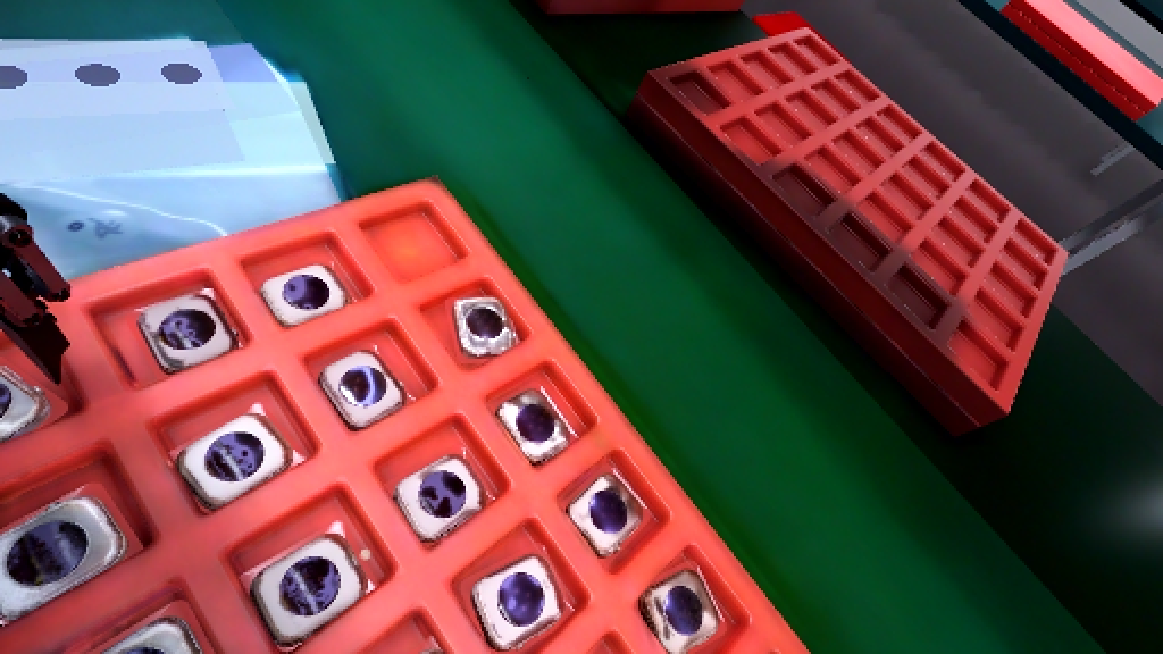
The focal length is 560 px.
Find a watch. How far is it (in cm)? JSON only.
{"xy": [432, 512], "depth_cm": 30.2}
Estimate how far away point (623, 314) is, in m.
0.46
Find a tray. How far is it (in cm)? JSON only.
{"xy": [975, 298], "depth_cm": 60.2}
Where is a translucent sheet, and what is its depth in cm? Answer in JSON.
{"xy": [266, 132], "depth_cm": 42.0}
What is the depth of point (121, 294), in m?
0.30
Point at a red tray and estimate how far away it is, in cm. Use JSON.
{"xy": [126, 416], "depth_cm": 27.2}
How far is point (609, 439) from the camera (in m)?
0.36
